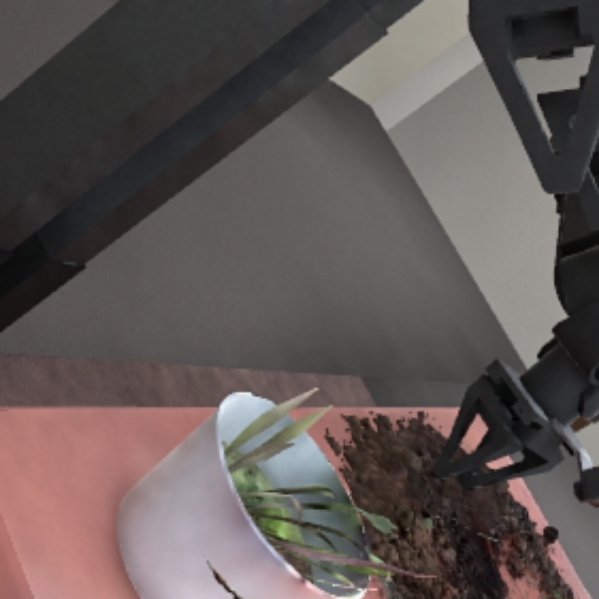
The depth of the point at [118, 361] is 2205 millimeters.
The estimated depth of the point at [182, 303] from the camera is 2585 millimeters.
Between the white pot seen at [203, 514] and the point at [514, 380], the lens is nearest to the white pot seen at [203, 514].
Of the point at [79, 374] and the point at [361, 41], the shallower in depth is the point at [361, 41].
